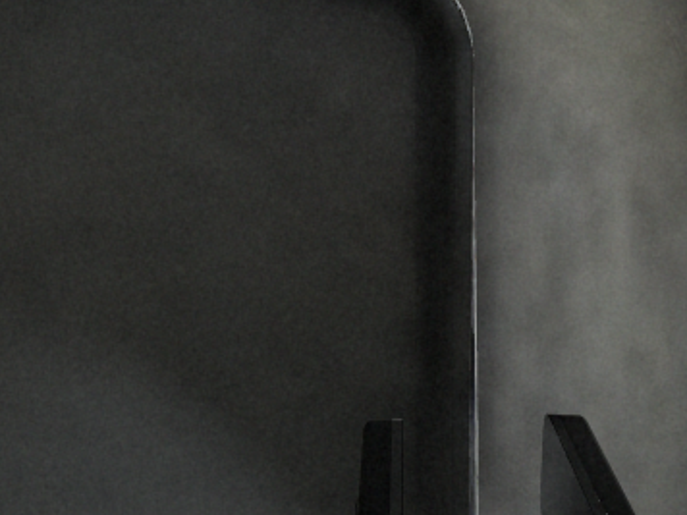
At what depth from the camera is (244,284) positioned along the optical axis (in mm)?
154

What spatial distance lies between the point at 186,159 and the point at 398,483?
0.294 feet

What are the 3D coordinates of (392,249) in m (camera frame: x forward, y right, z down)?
(0.150, 0.013, -0.002)

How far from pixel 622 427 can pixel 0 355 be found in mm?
158

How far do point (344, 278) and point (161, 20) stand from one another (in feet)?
0.24

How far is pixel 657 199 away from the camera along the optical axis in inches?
5.61

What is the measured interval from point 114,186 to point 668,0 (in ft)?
0.42

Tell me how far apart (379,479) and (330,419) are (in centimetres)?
6.6

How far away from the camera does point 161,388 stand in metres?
0.16

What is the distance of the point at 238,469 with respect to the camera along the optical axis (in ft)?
0.54

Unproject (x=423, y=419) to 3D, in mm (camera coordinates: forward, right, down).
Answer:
(158, 21, 41)

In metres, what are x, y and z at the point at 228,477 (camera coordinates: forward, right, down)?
(0.165, -0.028, 0.055)

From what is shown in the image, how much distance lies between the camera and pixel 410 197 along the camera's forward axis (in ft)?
0.48

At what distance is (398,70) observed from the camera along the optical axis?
14.0cm

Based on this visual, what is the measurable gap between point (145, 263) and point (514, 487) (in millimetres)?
120

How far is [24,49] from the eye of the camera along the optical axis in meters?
0.14

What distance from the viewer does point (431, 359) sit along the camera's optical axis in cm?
15.4

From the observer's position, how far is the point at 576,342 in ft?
0.54
